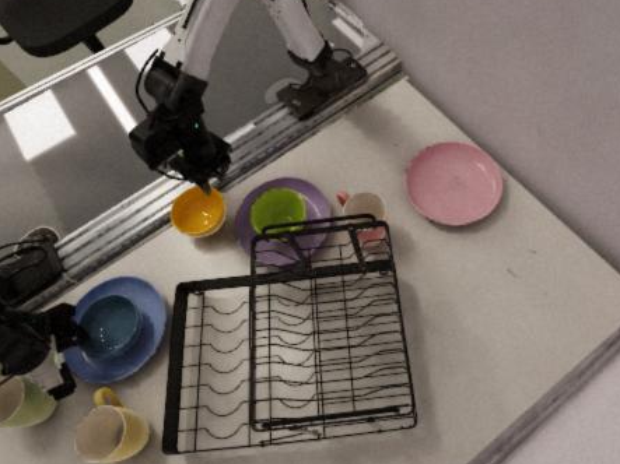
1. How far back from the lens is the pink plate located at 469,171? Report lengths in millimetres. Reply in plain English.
Somewhere near 968 millimetres.
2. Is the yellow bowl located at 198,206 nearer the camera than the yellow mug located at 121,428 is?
No.
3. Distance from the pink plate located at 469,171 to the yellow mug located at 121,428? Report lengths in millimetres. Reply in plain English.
Roughly 820 millimetres.
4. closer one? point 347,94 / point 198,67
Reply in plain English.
The closer one is point 198,67.
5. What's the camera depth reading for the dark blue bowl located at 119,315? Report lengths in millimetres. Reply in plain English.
Maybe 966 millimetres.
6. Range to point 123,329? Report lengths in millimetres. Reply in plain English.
Depth: 952 millimetres.
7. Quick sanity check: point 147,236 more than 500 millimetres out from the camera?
Yes.
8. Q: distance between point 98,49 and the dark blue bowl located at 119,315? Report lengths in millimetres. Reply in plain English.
I get 1625 millimetres.
